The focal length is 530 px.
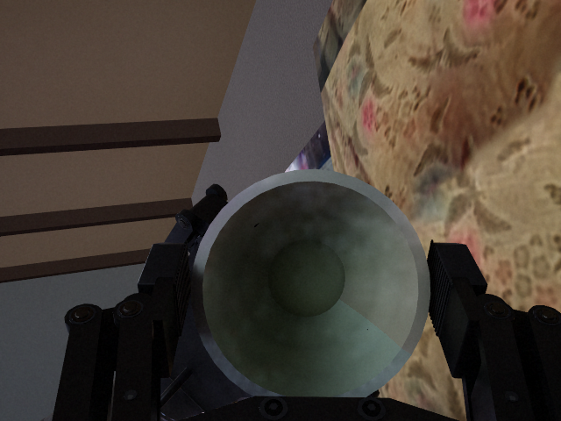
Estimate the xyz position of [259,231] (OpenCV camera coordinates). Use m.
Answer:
(-0.006, 0.006, 0.156)

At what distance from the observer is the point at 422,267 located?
13.3 centimetres

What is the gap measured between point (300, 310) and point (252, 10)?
148.5 cm

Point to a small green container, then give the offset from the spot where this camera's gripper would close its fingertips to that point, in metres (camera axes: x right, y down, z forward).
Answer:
[353,251], offset (0.015, -0.002, 0.016)

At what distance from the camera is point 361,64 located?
74.6 centimetres

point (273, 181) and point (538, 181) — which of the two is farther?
point (538, 181)

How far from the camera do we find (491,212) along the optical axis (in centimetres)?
49.6

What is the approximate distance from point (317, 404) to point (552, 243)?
39.8cm

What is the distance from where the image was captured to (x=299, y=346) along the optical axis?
157mm

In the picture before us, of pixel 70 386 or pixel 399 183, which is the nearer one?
pixel 70 386

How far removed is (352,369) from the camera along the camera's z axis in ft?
0.467

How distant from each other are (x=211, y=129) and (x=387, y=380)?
1.931 metres

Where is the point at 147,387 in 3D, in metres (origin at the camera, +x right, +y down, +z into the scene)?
(-0.024, 0.033, 0.098)

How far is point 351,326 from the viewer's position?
0.514 feet

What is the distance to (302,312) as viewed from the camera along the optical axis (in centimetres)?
16.3

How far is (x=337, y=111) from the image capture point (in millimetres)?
859

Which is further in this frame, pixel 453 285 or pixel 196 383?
pixel 196 383

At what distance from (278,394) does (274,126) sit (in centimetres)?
134.7
